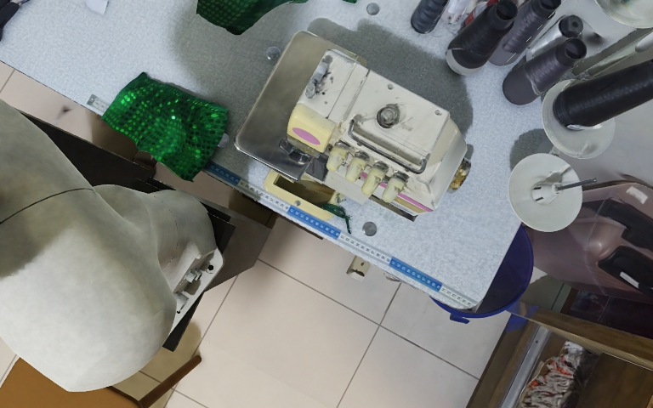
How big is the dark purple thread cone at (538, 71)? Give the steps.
Real span ≈ 16.3 cm
Endpoints: (506, 98), (580, 39)
Span in pixels = √((580 - 506)² + (98 - 39)²) = 95 px
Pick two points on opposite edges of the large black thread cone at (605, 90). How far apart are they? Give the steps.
Real span ≈ 6.3 cm
Endpoints: (600, 75), (614, 117)
Span in pixels = √((614 - 600)² + (117 - 75)²) = 44 px
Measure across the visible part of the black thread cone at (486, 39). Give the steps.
Real span ≈ 5.9 cm
Endpoints: (469, 23), (496, 49)
Span in pixels = √((496 - 469)² + (49 - 23)²) = 37 px
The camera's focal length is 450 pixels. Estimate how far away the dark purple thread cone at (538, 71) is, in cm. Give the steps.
Depth = focal length × real span / span in pixels = 450 × 16.3 / 95 = 77.2 cm
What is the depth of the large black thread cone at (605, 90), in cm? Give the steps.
Depth = focal length × real span / span in pixels = 450 × 6.3 / 44 = 64.4 cm
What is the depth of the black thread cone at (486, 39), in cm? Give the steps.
Depth = focal length × real span / span in pixels = 450 × 5.9 / 37 = 71.8 cm
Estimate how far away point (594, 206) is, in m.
1.112
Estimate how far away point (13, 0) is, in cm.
78.8
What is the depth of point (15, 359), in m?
1.470
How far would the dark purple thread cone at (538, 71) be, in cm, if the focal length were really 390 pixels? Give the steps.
Depth = focal length × real span / span in pixels = 390 × 16.3 / 95 = 66.9 cm
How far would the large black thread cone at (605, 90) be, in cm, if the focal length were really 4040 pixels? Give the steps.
Depth = focal length × real span / span in pixels = 4040 × 6.3 / 44 = 578.5 cm
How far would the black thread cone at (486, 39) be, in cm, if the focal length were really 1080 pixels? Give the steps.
Depth = focal length × real span / span in pixels = 1080 × 5.9 / 37 = 172.2 cm
